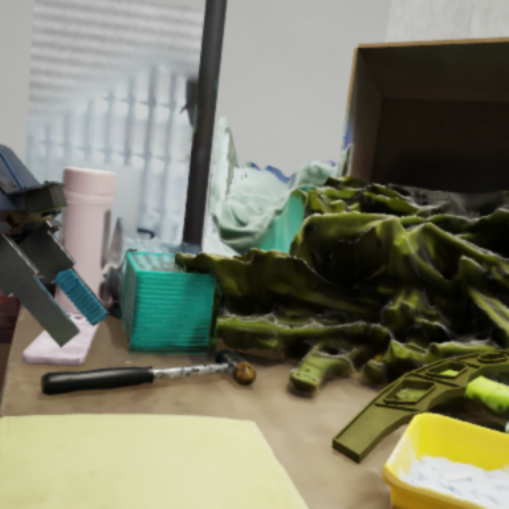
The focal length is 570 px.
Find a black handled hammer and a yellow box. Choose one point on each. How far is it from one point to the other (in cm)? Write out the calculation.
Black handled hammer: pixel (98, 378), depth ~ 51.9 cm
Yellow box: pixel (427, 427), depth ~ 43.6 cm
Offset in the image plane ~ 27.8 cm
Depth offset = 51.9 - 43.6 = 8.3 cm
Straight-line distance = sqrt(offset in the image plane**2 + depth offset**2) = sqrt(27.8**2 + 8.3**2) = 29.0 cm
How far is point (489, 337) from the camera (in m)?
0.66
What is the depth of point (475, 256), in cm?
71.7
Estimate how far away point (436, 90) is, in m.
1.21
